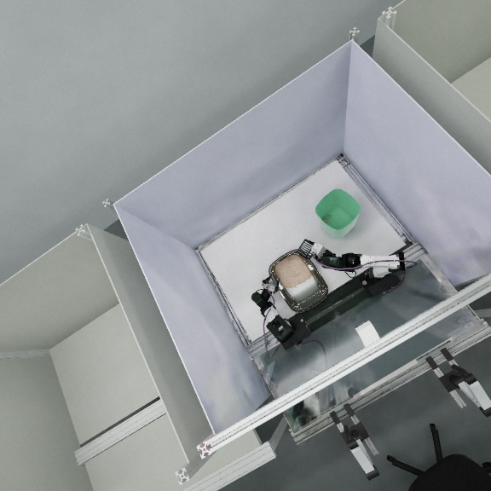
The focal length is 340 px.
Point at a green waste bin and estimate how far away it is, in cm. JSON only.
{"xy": [343, 222], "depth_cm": 213.0}
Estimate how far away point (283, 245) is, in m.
2.21
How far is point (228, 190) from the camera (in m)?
1.92
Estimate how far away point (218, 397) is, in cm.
136.4
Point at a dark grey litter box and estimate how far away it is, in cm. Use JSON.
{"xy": [303, 290], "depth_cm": 210.2}
